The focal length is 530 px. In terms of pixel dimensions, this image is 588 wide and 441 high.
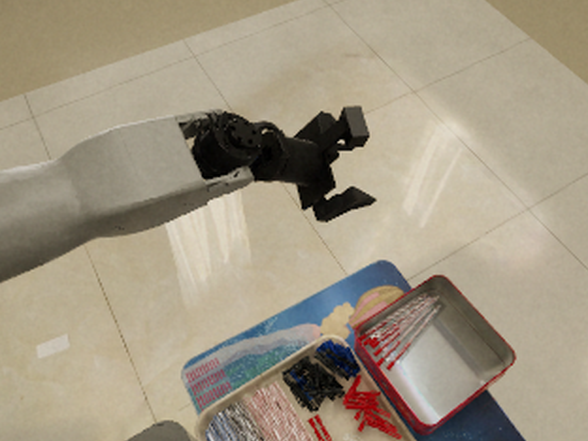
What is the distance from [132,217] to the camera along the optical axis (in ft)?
1.819

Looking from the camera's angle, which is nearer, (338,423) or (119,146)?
(119,146)

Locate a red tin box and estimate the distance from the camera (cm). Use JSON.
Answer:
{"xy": [453, 362], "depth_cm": 84.9}

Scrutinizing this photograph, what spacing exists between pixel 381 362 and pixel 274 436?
0.203 metres

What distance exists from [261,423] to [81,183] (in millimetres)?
478

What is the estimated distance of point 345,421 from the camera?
0.814m

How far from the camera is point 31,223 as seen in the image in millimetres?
516

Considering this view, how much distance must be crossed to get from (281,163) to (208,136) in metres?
0.089

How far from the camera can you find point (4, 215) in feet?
1.668

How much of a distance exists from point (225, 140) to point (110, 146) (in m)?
0.114

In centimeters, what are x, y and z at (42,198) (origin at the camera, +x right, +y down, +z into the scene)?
(-23.4, -2.0, 52.1)

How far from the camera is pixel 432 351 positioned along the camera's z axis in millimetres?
863

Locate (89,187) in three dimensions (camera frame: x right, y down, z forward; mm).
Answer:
(-196, -32, 533)

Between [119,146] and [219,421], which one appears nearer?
[119,146]

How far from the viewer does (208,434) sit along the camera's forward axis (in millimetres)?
816

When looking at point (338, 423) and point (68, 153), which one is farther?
point (338, 423)

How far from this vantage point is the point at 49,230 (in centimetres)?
52.6

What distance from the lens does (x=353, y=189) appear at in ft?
2.154
